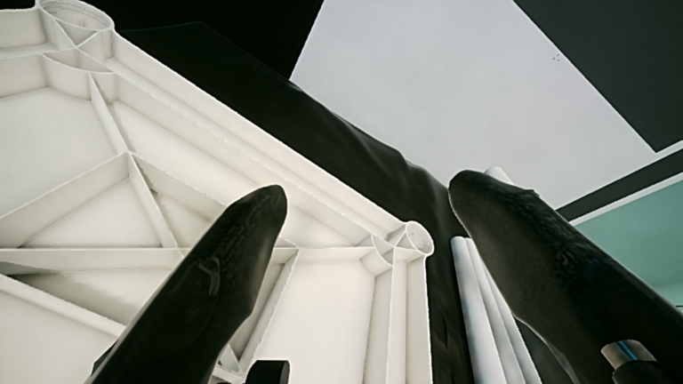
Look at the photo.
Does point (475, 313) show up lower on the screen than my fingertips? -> Yes.
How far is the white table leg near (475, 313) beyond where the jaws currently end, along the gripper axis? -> Ignoring sideways offset, the white table leg near (475, 313) is ahead of the fingertips along the tool axis by 10.4 centimetres.
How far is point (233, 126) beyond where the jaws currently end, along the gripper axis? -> Ignoring sideways offset, point (233, 126) is ahead of the fingertips along the tool axis by 22.0 centimetres.
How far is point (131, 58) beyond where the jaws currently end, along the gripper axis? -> Ignoring sideways offset, point (131, 58) is ahead of the fingertips along the tool axis by 23.3 centimetres.
